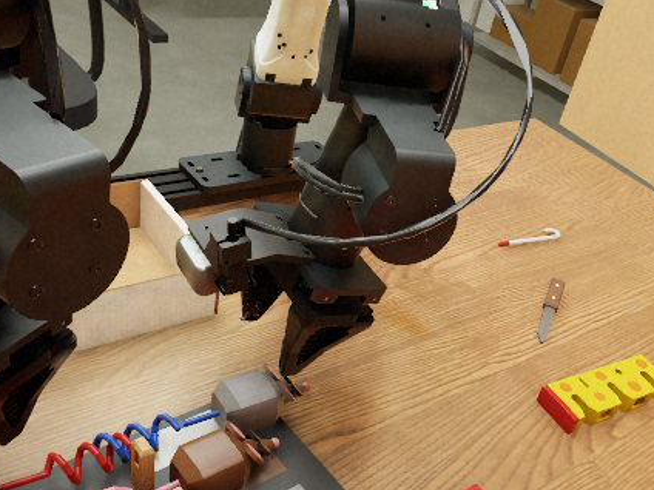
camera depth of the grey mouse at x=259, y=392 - 56.6 centimetres
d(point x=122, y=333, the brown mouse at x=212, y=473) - 20.1 centimetres
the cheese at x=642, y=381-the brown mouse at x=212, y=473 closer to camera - The brown mouse
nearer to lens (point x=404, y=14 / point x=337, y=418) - Point x=404, y=14
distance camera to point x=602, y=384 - 67.5 centimetres
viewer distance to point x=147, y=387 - 61.4 centimetres
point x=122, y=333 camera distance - 65.2 centimetres
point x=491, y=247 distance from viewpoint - 89.7 centimetres
